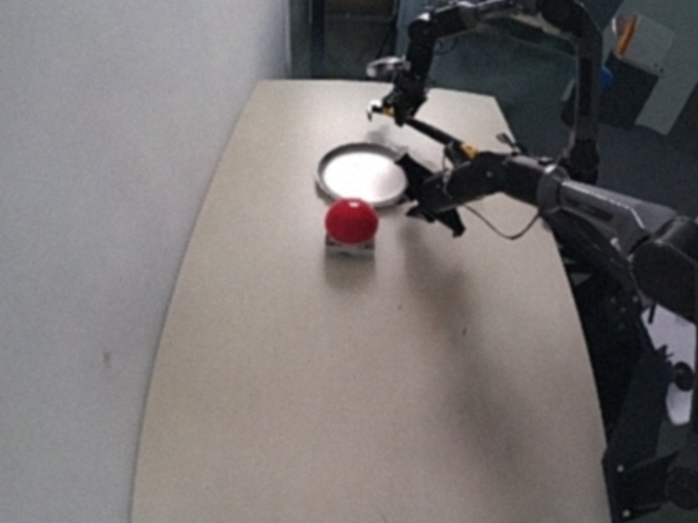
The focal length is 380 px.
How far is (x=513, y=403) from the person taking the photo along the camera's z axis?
48.5cm

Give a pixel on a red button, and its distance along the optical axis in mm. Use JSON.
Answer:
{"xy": [358, 237], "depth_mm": 594}

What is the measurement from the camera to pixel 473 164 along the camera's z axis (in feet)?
1.532

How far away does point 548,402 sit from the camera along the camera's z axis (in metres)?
0.485

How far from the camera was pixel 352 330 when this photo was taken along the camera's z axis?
0.553m

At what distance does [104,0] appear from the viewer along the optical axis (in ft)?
0.967

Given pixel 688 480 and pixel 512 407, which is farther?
pixel 512 407

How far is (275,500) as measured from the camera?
404 mm

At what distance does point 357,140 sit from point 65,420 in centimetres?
75.8

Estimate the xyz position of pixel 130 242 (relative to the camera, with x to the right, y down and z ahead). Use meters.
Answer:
(-0.289, -0.030, 0.446)

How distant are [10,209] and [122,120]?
20.8cm

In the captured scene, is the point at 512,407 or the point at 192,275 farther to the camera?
the point at 192,275

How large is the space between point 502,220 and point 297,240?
0.395 meters

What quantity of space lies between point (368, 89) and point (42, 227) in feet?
2.976

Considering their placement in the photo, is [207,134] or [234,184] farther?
[234,184]

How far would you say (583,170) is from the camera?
24.19 inches

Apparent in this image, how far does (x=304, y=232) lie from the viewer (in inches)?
26.13

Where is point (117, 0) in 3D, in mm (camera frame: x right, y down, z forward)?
(-276, -313, 318)
